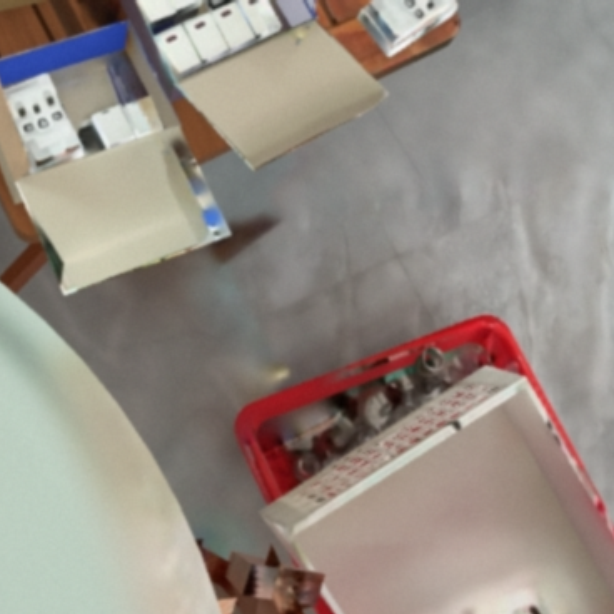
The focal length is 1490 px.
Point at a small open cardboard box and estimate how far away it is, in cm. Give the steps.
Position in the image: (92, 226)
Edges: (10, 191), (176, 115)
Size in pixels = sqrt((176 - 10)^2 + (191 - 115)^2) = 183 px
Real size ≈ 14.8 cm
Depth = focal length * real size / size in pixels = 1490 * 14.8 / 183 = 120.5 cm
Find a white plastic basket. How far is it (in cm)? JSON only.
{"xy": [563, 606], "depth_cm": 162.3}
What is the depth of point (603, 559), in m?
1.573
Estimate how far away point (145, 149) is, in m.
1.176
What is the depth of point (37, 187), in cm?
116.1
